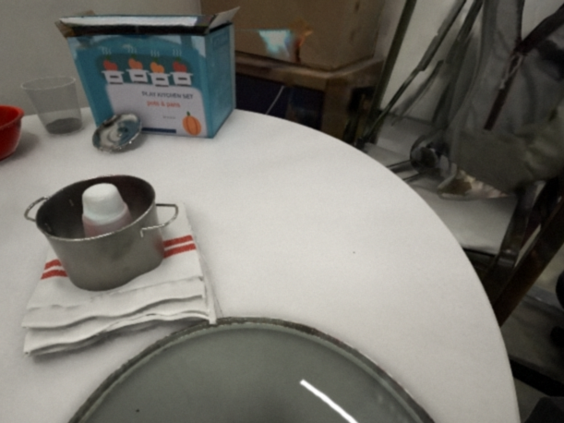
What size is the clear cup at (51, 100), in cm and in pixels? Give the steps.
Actual span ≈ 11.5 cm
Endpoints: (47, 76), (57, 134)
Span in pixels = √((57 − 47)² + (134 − 76)²) = 59 px
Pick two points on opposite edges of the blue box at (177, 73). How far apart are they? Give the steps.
Actual span ≈ 28.3 cm
Endpoints: (79, 76), (235, 72)
Span in pixels = √((235 − 79)² + (76 − 72)²) = 156 px
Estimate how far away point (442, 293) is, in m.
0.290
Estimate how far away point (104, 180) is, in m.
0.307
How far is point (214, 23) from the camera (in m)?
0.496
